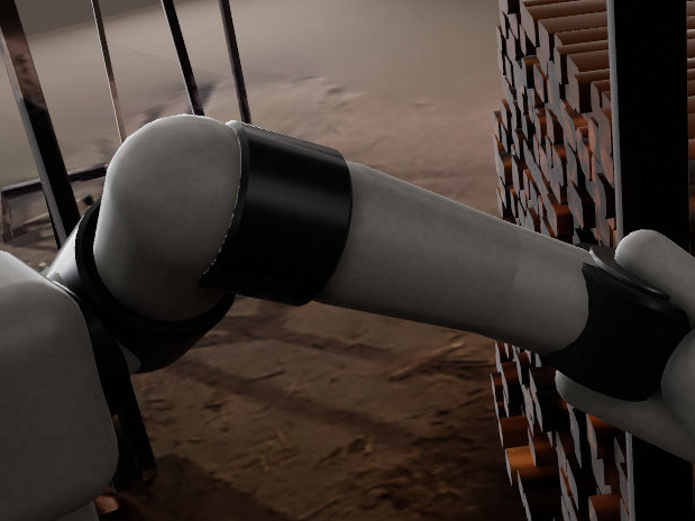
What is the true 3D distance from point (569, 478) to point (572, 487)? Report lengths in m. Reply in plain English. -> A string stretched from point (569, 478) to point (572, 487) would measure 0.017 m.
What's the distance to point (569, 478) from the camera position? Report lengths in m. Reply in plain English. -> Point (569, 478) sits 1.703 m from the camera.
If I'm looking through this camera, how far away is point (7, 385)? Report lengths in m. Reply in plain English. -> The picture puts point (7, 385) at a depth of 0.559 m.
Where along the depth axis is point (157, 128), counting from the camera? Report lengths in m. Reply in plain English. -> From where the picture was taken, point (157, 128) is about 0.558 m away.
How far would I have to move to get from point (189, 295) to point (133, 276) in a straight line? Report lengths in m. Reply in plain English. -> As the crow flies, point (189, 295) to point (133, 276) is 0.030 m.
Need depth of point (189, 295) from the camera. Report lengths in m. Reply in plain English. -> The distance from the camera to point (189, 295) is 0.594 m.
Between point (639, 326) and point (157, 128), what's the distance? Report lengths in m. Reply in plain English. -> The straight-line distance between point (639, 326) and point (157, 128) is 0.281 m.
